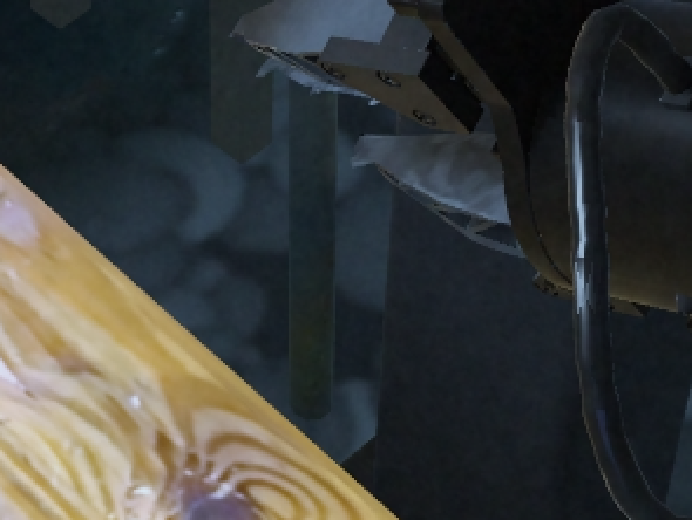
For this image, determine the depth of pixel x=531, y=507.
1383 millimetres

Is pixel x=676, y=195 nearer to the camera than pixel x=418, y=226, or the other way round?
pixel x=676, y=195

Check whether the distance from the camera to pixel x=388, y=40 is below 1000 millimetres. Reply YES or NO.
YES

Hey, which is nearer the camera, pixel x=514, y=69 or pixel x=388, y=432?
pixel x=514, y=69

Find the depth of pixel x=505, y=216.
721 millimetres

